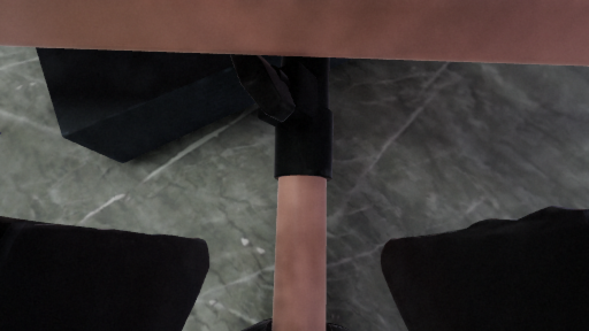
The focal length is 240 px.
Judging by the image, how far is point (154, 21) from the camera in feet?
0.171

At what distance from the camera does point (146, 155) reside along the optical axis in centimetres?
15.5

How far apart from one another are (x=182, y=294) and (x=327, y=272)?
3.53 inches

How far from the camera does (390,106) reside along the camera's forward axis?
169mm

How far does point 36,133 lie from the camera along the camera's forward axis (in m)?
0.158

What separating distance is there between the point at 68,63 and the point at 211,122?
0.239ft

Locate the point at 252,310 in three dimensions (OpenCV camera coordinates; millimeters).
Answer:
(-23, 80, 131)

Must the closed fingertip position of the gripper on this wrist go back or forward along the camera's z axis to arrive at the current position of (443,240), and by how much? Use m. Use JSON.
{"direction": "back", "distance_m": 0.032}

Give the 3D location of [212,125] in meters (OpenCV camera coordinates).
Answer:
(-0.056, -0.027, 0.162)

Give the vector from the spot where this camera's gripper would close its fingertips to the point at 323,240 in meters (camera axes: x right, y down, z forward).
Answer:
(0.011, 0.004, 0.003)

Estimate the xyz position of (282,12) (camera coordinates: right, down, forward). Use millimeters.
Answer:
(-2, -31, 49)

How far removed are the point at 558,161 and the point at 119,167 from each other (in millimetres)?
288

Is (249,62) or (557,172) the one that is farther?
(557,172)

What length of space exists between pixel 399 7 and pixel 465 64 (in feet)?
0.581

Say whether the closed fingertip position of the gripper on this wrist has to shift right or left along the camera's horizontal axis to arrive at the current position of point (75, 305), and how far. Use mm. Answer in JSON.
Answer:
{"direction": "left", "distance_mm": 32}

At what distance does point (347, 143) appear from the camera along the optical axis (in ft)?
0.527

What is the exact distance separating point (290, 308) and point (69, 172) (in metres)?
0.163

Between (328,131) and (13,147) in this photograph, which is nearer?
(328,131)

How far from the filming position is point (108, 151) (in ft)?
0.434

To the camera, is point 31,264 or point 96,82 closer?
point 31,264

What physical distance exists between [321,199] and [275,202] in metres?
0.064

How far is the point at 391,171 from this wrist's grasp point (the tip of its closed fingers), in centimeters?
9.7

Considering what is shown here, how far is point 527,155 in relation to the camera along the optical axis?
0.161m

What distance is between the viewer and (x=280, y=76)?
8.1cm

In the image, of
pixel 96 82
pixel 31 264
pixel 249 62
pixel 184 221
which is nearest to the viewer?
pixel 31 264

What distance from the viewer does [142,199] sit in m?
0.147

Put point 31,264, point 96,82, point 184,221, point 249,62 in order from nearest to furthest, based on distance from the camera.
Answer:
1. point 31,264
2. point 249,62
3. point 96,82
4. point 184,221
